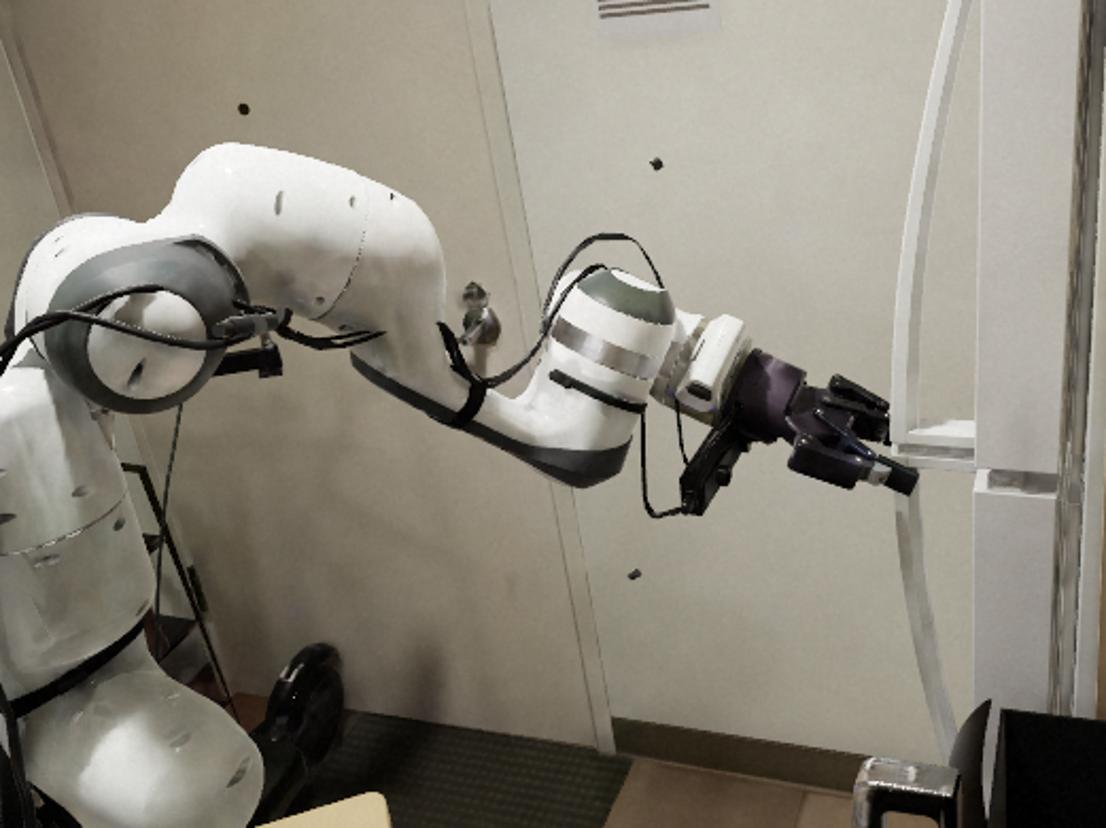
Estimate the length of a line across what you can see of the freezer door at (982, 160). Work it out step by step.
Physical span ~ 13.1 cm
Edge pixels: (914, 157), (1099, 166)
Span in pixels = sqrt((1099 - 914)**2 + (166 - 157)**2) = 185 px
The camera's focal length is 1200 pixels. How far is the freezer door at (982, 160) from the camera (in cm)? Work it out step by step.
Distance from the camera = focal length * physical span / span in pixels = 1200 * 13.1 / 185 = 85.0 cm
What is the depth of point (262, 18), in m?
1.986
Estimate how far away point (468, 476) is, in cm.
225.8
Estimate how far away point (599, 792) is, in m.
2.324
